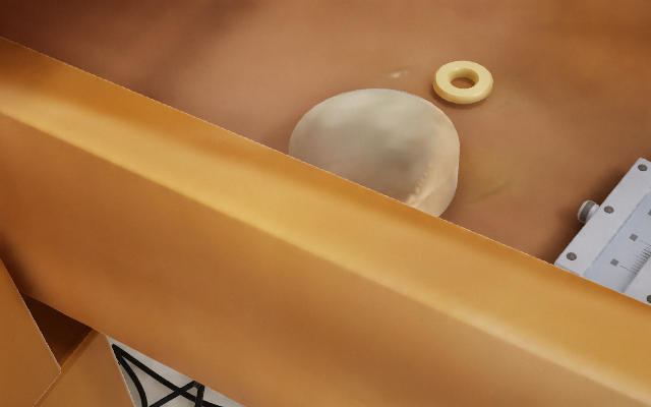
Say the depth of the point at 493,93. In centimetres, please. 26.7
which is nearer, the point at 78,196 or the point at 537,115 point at 78,196
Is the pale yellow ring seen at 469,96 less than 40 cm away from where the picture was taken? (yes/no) Yes.
